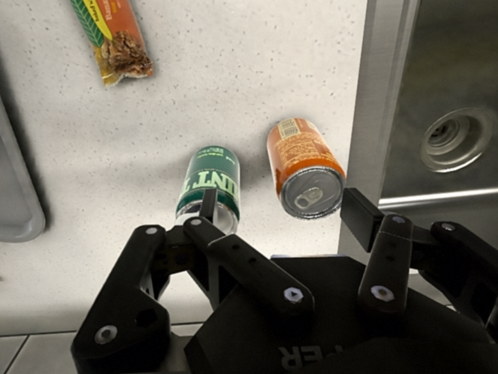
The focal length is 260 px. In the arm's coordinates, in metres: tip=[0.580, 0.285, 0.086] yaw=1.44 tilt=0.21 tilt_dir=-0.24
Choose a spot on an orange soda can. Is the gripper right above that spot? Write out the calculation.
Orange soda can: pixel (314, 166)
Going straight down, the gripper lands at: (261, 120)
Error right in the picture ≈ 0.033 m
Error up in the picture ≈ 0.004 m
Picture right, in the arm's axes = (cos(yaw), sin(yaw)) = (cos(1.44), sin(1.44)) = (0.130, 0.991)
Picture up, in the arm's axes = (-sin(yaw), cos(yaw)) = (-0.991, 0.130)
Move = error right · picture right + error up · picture up = 0.033 · (0.130, 0.991) + 0.004 · (-0.991, 0.130) = (0.000, 0.033) m
Target = tip + move = (0.580, 0.285) + (0.000, 0.033) = (0.580, 0.318) m
Length of the move = √(0.000² + 0.033²) = 0.033 m
Lined up (within 0.02 m)? 0.033 ≥ 0.02, so no
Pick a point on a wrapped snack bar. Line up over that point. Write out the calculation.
Wrapped snack bar: pixel (109, 43)
Going straight down, the gripper lands at: (261, 120)
Error right in the picture ≈ -0.133 m
Error up in the picture ≈ 0.077 m
Picture right, in the arm's axes = (cos(yaw), sin(yaw)) = (cos(1.44), sin(1.44)) = (0.130, 0.991)
Picture up, in the arm's axes = (-sin(yaw), cos(yaw)) = (-0.991, 0.130)
Move = error right · picture right + error up · picture up = -0.133 · (0.130, 0.991) + 0.077 · (-0.991, 0.130) = (-0.094, -0.122) m
Target = tip + move = (0.580, 0.285) + (-0.094, -0.122) = (0.486, 0.163) m
Length of the move = √((-0.094)² + (-0.122)²) = 0.154 m
Already lined up (within 0.02 m)? 0.154 ≥ 0.02, so no
